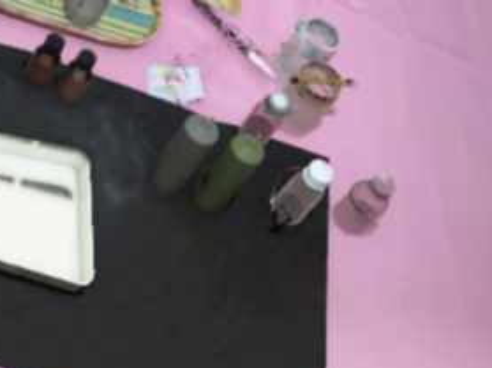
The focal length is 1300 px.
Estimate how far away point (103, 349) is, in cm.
127.1
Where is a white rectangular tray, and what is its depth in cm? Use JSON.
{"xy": [29, 235], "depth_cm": 129.9}
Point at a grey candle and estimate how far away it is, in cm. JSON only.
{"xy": [201, 136], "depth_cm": 129.7}
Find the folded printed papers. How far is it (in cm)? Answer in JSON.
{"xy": [171, 83], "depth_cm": 145.5}
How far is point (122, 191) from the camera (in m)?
1.367
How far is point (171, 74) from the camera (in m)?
1.460
